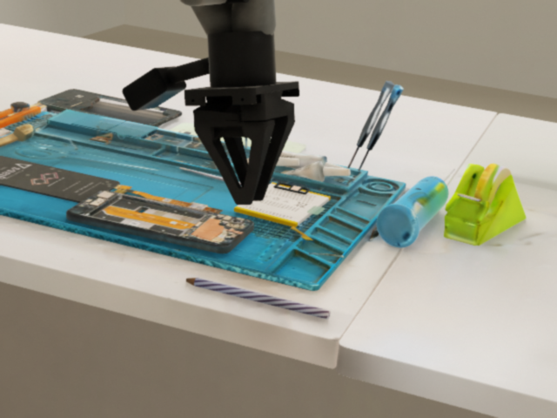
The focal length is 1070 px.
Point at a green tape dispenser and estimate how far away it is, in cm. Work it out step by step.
Position in the image: (483, 205)
Edge pixels: (485, 168), (485, 241)
Size in the image = 241 - 168 = 73 px
Actual size: about 7.4 cm
Depth = focal length * actual size / size in the image = 1070 * 7.4 / 73 = 108.5 cm
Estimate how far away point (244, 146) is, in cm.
121.4
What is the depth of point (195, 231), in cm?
97.7
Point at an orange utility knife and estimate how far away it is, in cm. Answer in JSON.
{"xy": [9, 118], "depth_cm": 123.9}
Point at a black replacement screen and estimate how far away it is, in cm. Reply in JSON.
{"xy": [10, 175], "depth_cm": 109.0}
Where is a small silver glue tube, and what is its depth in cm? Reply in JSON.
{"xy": [313, 171], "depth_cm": 113.3}
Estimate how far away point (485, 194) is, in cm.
104.4
